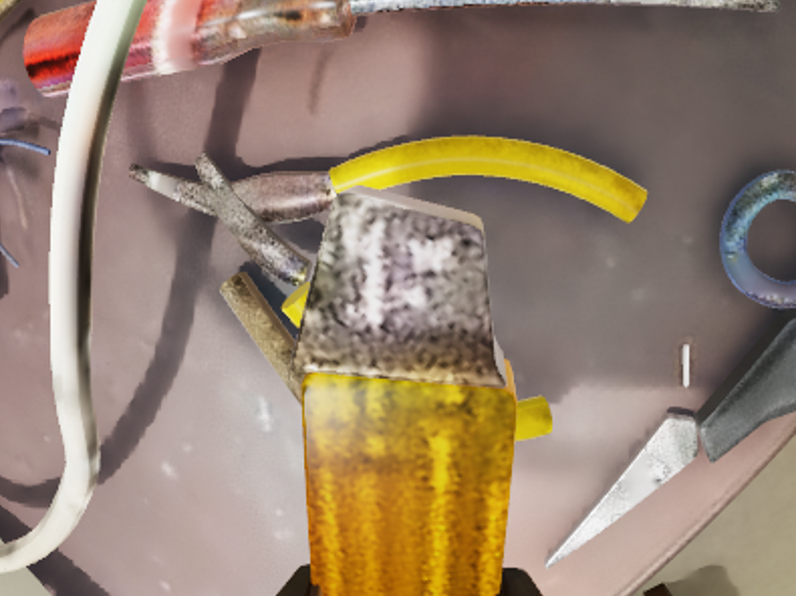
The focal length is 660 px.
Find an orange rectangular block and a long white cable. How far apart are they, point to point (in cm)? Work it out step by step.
Orange rectangular block: at (422, 383), depth: about 7.0 cm
Long white cable: at (69, 355), depth: about 11.5 cm
Difference across the image: about 6.8 cm
Depth difference = 11.5 - 7.0 = 4.5 cm
Total distance = sqrt(difference across the image^2 + depth difference^2) = sqrt(6.8^2 + 4.5^2) = 8.2 cm
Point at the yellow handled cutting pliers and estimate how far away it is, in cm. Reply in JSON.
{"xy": [264, 198], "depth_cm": 14.6}
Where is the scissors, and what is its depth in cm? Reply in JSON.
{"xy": [786, 387], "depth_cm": 14.3}
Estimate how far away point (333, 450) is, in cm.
7.2
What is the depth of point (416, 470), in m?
0.072
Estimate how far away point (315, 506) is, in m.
0.074
